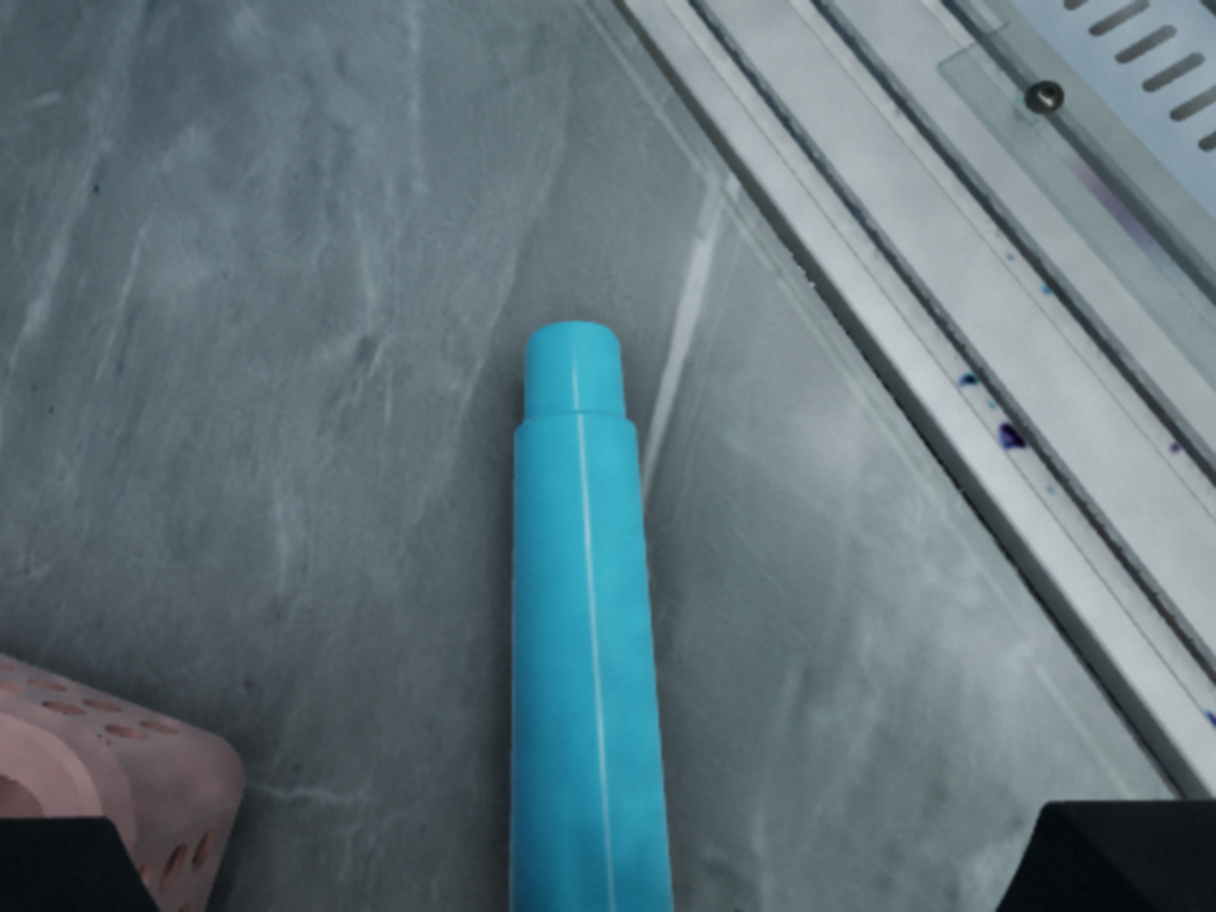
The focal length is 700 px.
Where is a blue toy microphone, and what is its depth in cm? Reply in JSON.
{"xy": [581, 520], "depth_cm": 15.3}
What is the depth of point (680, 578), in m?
0.179
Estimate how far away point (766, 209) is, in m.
0.204
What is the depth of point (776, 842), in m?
0.164
